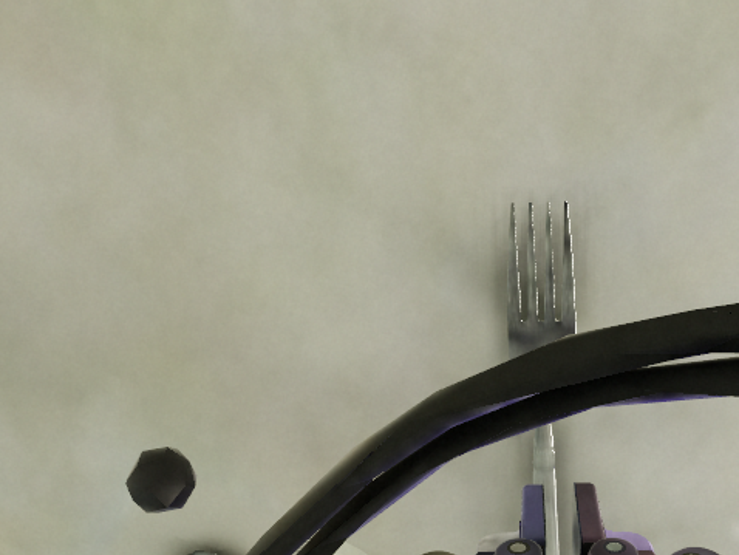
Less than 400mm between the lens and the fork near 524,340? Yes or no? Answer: yes
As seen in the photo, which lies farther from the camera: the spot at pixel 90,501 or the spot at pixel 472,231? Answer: the spot at pixel 90,501
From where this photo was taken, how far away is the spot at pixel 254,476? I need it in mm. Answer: 241mm
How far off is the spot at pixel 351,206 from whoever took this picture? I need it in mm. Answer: 220mm
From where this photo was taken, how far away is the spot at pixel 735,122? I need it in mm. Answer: 178mm
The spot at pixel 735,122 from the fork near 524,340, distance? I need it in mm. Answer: 103mm
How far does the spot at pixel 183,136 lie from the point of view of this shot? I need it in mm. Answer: 235mm
